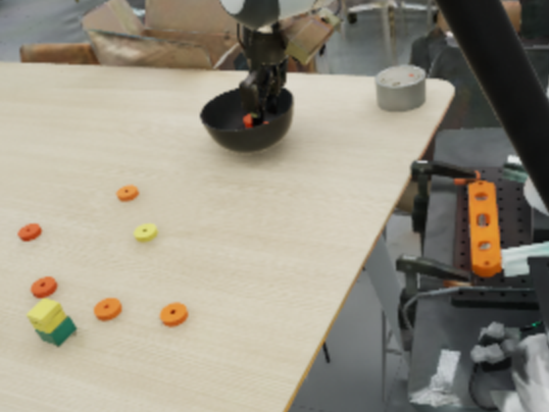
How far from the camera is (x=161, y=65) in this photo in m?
1.50

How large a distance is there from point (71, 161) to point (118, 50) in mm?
439

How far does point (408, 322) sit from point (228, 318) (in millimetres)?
241

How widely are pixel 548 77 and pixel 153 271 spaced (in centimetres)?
95.7

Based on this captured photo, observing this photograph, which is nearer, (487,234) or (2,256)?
(487,234)

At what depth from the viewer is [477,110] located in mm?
1327

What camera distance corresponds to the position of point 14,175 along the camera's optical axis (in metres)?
1.19

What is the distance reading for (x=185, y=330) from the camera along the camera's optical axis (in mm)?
746

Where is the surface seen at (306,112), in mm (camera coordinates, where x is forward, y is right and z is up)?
(1172, 66, 177)

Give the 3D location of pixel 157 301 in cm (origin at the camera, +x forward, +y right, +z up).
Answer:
(80.4, -15.9, -13.2)

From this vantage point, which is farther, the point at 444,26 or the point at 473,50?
the point at 444,26

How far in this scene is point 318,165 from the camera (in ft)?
3.30

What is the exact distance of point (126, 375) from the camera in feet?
2.31

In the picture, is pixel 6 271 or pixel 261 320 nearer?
pixel 261 320

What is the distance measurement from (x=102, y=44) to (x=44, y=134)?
1.064 feet

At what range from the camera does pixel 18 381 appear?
73.2 cm

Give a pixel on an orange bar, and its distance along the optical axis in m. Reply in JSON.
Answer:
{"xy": [483, 203], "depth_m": 0.816}

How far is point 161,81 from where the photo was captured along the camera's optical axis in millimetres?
1435
